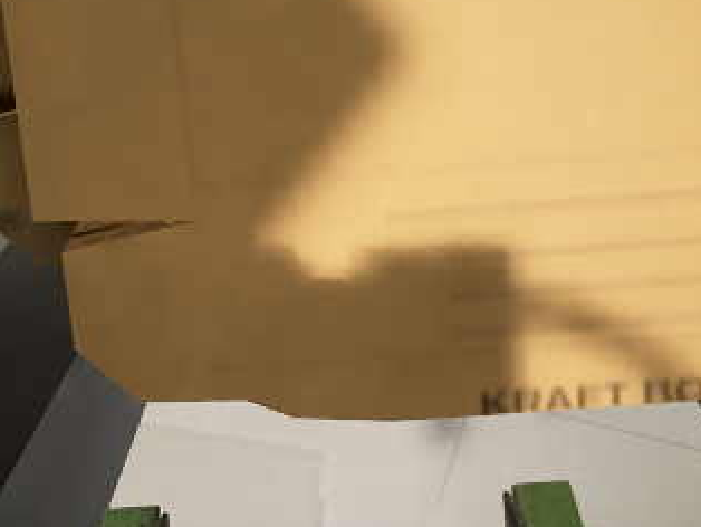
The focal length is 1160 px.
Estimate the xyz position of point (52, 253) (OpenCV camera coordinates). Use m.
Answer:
(-0.056, -0.002, 0.219)

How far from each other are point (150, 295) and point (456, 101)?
0.060 metres

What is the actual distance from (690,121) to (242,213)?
7.4cm

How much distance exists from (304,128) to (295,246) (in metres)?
0.020

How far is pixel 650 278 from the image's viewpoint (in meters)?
0.194

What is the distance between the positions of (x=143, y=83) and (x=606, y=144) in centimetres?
7.5

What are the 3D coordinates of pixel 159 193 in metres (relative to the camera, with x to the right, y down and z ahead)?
(-0.031, -0.012, 0.189)

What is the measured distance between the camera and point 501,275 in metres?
0.194

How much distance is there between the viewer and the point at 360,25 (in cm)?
18.1

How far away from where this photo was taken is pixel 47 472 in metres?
0.747

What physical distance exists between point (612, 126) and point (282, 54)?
5.4 centimetres

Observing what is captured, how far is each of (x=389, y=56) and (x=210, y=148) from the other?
0.032 m

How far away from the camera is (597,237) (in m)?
0.192

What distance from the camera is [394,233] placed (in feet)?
0.628

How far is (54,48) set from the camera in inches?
7.13

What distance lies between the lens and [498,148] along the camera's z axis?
187 mm

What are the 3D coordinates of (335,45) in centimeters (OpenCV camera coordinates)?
(-0.2, -3.4, 18.1)

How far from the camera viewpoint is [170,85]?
0.183 m
